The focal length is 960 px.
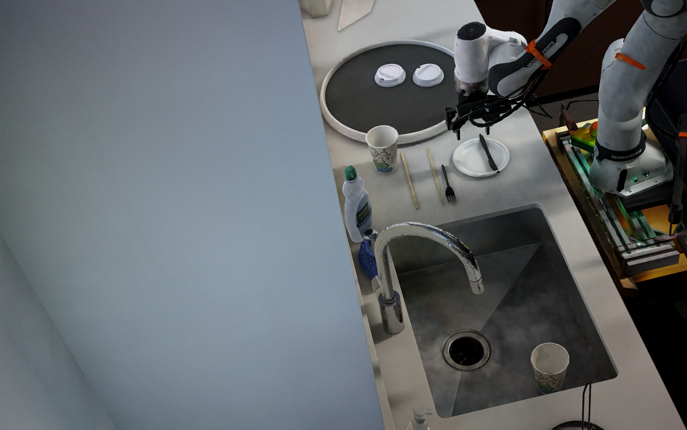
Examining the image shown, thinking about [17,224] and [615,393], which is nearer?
[17,224]

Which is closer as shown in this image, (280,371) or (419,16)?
(280,371)

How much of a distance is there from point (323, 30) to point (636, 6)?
136.3 centimetres

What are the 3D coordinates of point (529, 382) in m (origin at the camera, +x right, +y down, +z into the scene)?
(0.450, 0.405, 2.320)

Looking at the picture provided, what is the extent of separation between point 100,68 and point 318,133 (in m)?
0.28

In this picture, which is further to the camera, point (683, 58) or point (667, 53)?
point (683, 58)

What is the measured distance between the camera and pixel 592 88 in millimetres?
4059

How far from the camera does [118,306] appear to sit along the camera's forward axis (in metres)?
1.38

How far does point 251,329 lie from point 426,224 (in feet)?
2.01

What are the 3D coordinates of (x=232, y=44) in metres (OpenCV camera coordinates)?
(-0.127, -0.194, 1.095)

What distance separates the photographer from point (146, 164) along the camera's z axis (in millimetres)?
1198

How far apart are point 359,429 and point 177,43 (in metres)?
0.89

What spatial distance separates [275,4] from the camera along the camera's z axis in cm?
106.7

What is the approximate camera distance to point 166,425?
1.61 metres

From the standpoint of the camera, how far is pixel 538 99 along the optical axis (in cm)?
406.0

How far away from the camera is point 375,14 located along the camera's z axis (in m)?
3.15

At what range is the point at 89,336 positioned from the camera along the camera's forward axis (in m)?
1.41

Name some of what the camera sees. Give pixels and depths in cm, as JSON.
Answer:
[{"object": "dish soap bottle", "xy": [355, 215], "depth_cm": 239.7}, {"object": "chrome tap spout", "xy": [380, 253], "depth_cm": 207.4}, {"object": "paper coffee cup", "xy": [384, 152], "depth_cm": 256.0}]
